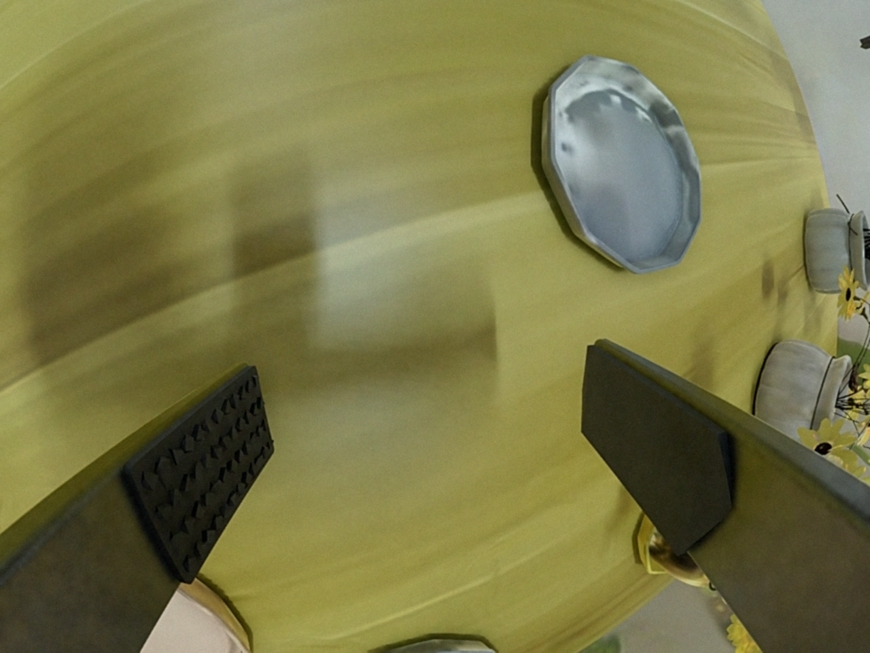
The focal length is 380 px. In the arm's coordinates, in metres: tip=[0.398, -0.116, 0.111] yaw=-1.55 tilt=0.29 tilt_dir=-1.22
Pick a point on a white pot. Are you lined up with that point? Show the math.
White pot: at (820, 377)
Spot straight below the gripper: (387, 364)
Error right in the image ≈ 0.307 m
Error up in the image ≈ -0.048 m
Image right, in the arm's axes = (cos(yaw), sin(yaw)) = (cos(-1.55), sin(-1.55)) = (0.021, -1.000)
Image up, in the arm's axes = (-sin(yaw), cos(yaw)) = (1.000, 0.021)
Move = error right × image right + error up × image up = 0.307 × (0.021, -1.000) + (-0.048) × (1.000, 0.021) = (-0.042, -0.308) m
Goal = tip + move = (0.398, -0.116) + (-0.042, -0.308) = (0.356, -0.424) m
Length of the move = √((-0.042)² + (-0.308)²) = 0.311 m
Lined up (within 0.02 m)? 0.311 ≥ 0.02, so no
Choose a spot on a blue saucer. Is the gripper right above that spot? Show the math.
Blue saucer: at (598, 107)
Spot straight below the gripper: (387, 364)
Error right in the image ≈ 0.109 m
Error up in the image ≈ 0.113 m
Image right, in the arm's axes = (cos(yaw), sin(yaw)) = (cos(-1.55), sin(-1.55)) = (0.021, -1.000)
Image up, in the arm's axes = (-sin(yaw), cos(yaw)) = (1.000, 0.021)
Move = error right × image right + error up × image up = 0.109 × (0.021, -1.000) + 0.113 × (1.000, 0.021) = (0.115, -0.107) m
Goal = tip + move = (0.398, -0.116) + (0.115, -0.107) = (0.513, -0.223) m
Length of the move = √(0.115² + (-0.107)²) = 0.157 m
Lined up (within 0.02 m)? 0.157 ≥ 0.02, so no
